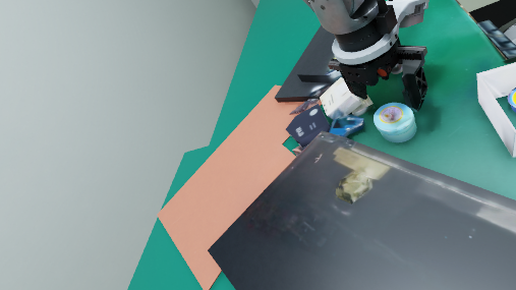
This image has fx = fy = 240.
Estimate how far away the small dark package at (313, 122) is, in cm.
44.9
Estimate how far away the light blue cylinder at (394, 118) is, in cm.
34.8
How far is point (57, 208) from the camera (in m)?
0.947
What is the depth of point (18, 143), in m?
0.903
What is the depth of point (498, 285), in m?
0.189
